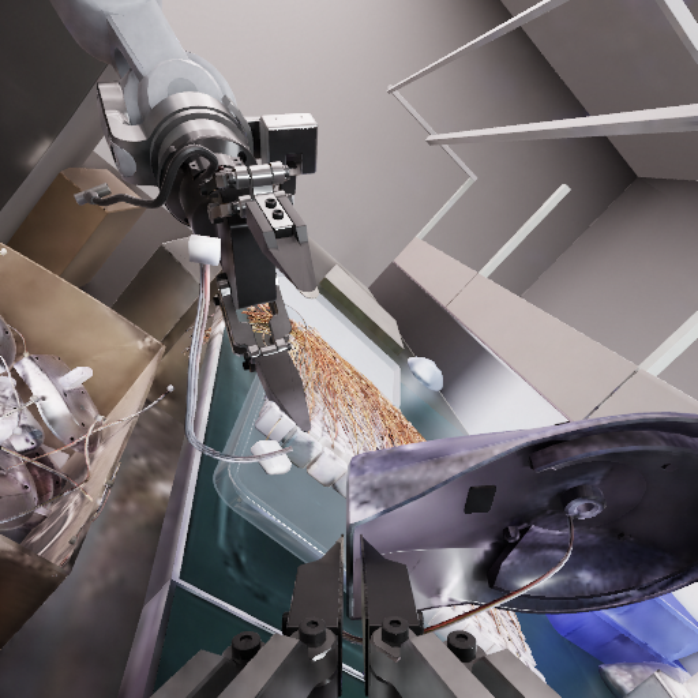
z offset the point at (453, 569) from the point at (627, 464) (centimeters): 3
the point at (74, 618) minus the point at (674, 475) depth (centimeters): 88
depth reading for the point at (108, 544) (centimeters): 126
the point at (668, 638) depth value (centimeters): 74
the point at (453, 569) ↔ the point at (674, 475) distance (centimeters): 8
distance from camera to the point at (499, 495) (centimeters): 18
